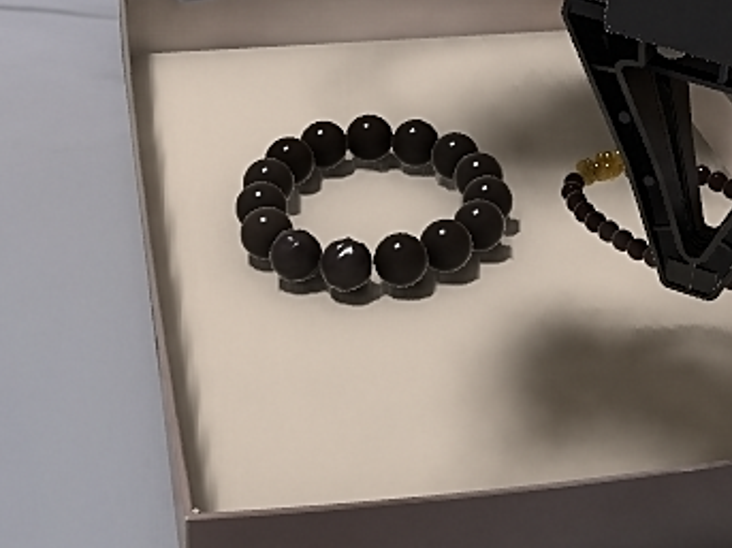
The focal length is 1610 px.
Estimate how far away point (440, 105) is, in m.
0.565
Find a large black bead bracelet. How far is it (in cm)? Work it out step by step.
Pixel: (457, 158)
Endpoints: (234, 212), (509, 191)
Span in pixels = sqrt((509 - 234)^2 + (212 - 191)^2) = 276 px
True span: about 8.2 cm
Distance = focal length * true span / span in pixels = 1610 * 8.2 / 276 = 47.8 cm
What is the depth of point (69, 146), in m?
0.533
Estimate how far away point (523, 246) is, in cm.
48.6
